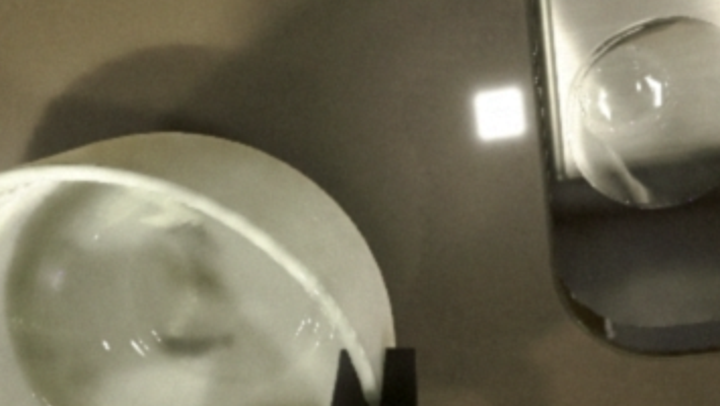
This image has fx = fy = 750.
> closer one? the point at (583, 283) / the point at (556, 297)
The point at (556, 297).
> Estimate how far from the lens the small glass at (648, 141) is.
14 inches.
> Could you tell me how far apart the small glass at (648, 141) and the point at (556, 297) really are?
7 inches.
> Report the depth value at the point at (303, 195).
7 inches.
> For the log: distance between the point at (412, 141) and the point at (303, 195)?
2 inches.
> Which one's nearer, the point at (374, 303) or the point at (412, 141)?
The point at (374, 303).
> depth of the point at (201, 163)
6 inches.
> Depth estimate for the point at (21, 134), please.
9 inches.
